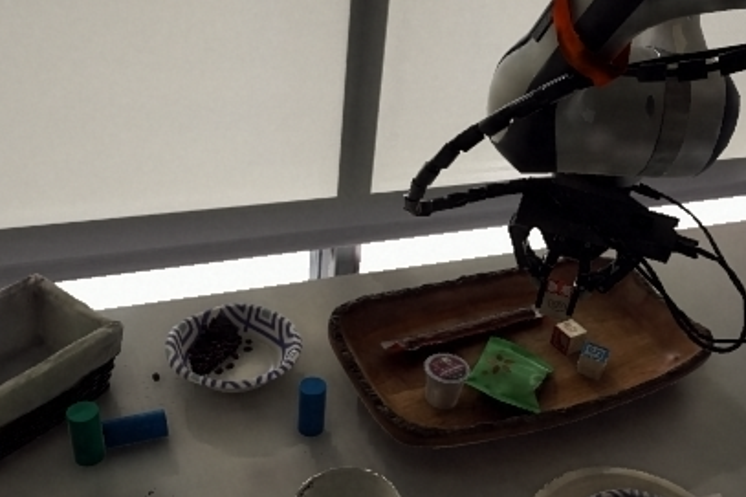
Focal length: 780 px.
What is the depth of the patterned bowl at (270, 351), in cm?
85.5
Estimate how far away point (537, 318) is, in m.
1.037
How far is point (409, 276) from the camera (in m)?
1.114
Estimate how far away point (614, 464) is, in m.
0.857
